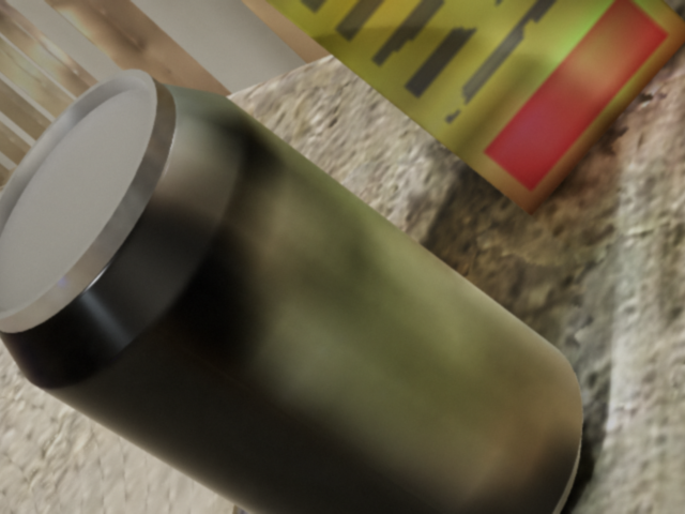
**Question:** is the black can at (194, 235) more distant from the lens than pixel (606, 168)
Yes or no?
**Answer:** No

**Question:** Which one is less deep in the scene, pixel (341, 20) or pixel (78, 403)?
**Answer:** Pixel (78, 403)

**Question:** What distance separates pixel (456, 450) from the camera?
**Answer:** About 321 mm

**Question:** What's the distance from my viewpoint to pixel (88, 67)?
**Answer:** About 1696 mm

**Question:** How far apart are the black can at (194, 235) and pixel (88, 67) in real space, point to point?
**Answer:** About 1441 mm

**Question:** how far away is pixel (299, 394) from the camera in this shot
**Answer:** About 303 mm

**Question:** depth from camera for pixel (295, 413)
**Answer:** About 304 mm

